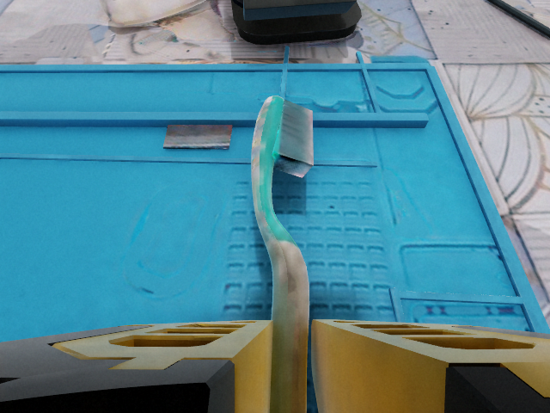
Question: Q: in the gripper's frame, how should the end effector translate to align with the metal blade?
(A) 4.0 cm to the right; 6.7 cm up (B) 4.0 cm to the right; 6.7 cm down (C) 4.0 cm to the left; 6.7 cm down (D) 4.0 cm to the left; 6.7 cm up
Answer: (D) 4.0 cm to the left; 6.7 cm up

Question: What distance is the metal blade from the camera at?
(A) 15.5 cm (B) 132.4 cm (C) 31.7 cm (D) 64.8 cm
Answer: (A) 15.5 cm

